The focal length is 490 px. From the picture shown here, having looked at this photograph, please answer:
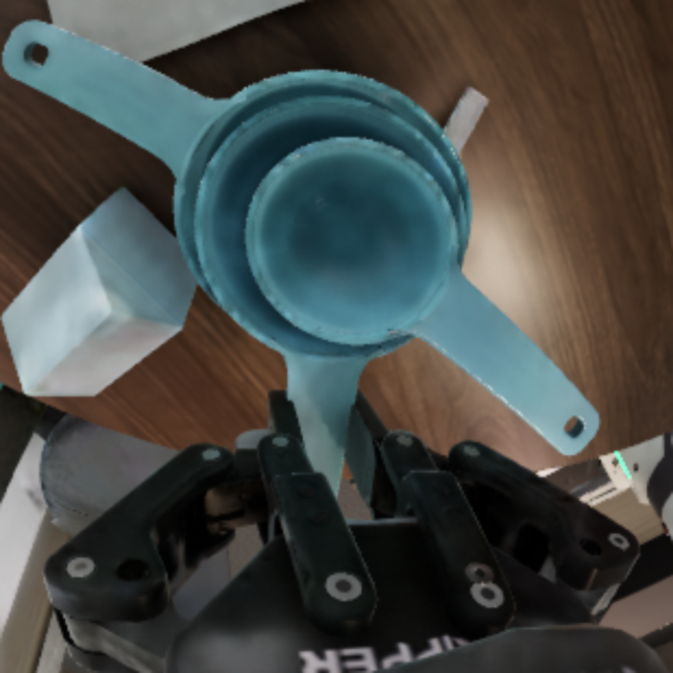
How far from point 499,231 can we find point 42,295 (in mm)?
187

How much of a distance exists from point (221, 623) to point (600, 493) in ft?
2.382

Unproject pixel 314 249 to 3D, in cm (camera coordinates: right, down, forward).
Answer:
(-0.7, -3.1, 17.2)

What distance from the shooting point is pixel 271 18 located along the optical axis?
15.9 cm

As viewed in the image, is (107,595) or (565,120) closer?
(107,595)

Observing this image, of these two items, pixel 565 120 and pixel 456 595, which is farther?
pixel 565 120

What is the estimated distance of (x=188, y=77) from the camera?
0.548 ft

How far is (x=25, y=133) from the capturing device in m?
0.166

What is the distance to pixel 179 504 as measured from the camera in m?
0.095

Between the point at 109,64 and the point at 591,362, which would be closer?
the point at 109,64

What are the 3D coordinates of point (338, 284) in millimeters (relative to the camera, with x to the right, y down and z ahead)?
(1, -18, 173)

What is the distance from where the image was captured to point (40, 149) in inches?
6.72

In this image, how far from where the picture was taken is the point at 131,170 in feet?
0.602

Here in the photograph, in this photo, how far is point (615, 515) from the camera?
729 mm

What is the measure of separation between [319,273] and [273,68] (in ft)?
0.272

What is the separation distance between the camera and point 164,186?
0.189 metres

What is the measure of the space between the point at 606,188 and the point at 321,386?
167mm
